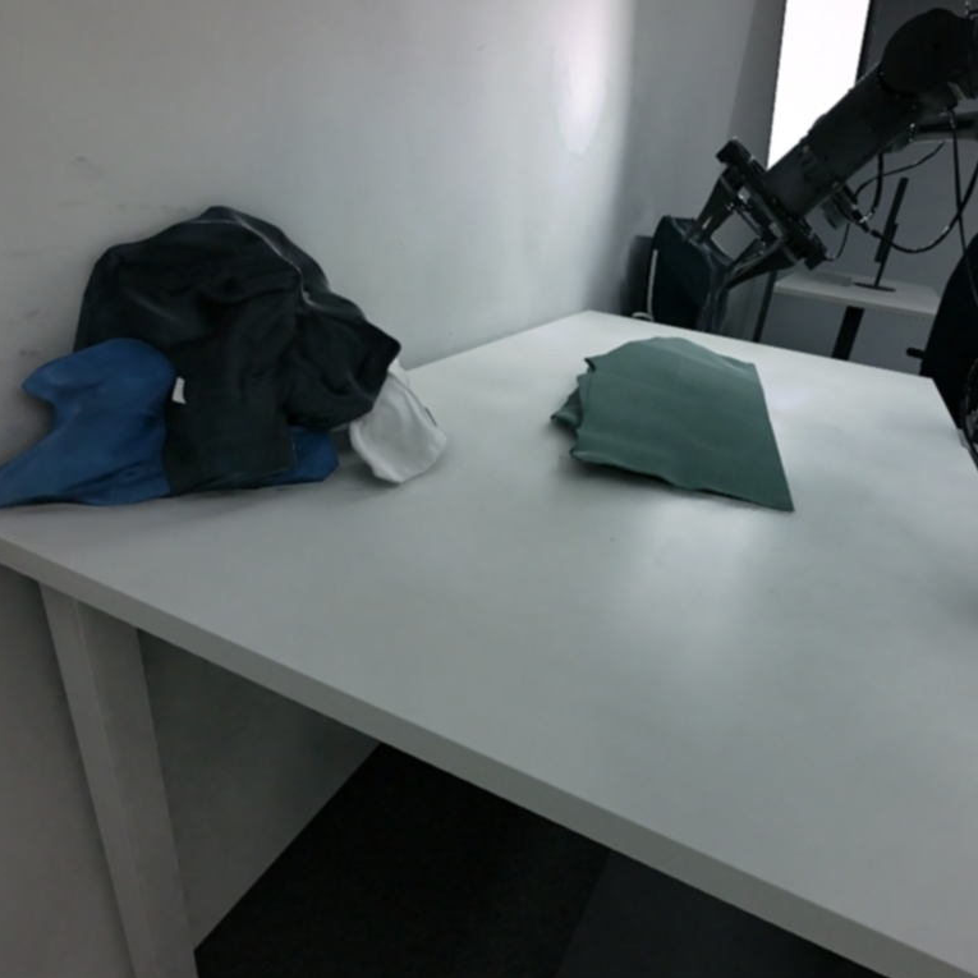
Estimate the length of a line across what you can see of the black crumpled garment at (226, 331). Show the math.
Actual size ≈ 21.8 cm
Endpoints: (167, 228), (293, 446)
Size in the image = √((293 − 167)² + (446 − 228)²) = 252 px
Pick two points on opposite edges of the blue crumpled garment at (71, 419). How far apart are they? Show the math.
Actual size ≈ 11.8 cm
Endpoints: (69, 354), (74, 503)
Size in the image = √((74 − 69)² + (503 − 354)²) = 149 px
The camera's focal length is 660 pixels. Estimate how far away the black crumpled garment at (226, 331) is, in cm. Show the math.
Distance from the camera = focal length × actual size / size in the image = 660 × 21.8 / 252 = 57.1 cm
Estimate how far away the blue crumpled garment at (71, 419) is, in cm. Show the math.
Distance from the camera = focal length × actual size / size in the image = 660 × 11.8 / 149 = 52.3 cm
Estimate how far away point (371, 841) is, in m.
1.091
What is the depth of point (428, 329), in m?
1.033
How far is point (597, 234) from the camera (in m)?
1.621
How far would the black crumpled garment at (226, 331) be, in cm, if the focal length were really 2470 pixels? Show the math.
Distance from the camera = focal length × actual size / size in the image = 2470 × 21.8 / 252 = 213.7 cm
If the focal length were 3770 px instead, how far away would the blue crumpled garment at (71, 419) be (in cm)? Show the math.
Distance from the camera = focal length × actual size / size in the image = 3770 × 11.8 / 149 = 298.6 cm
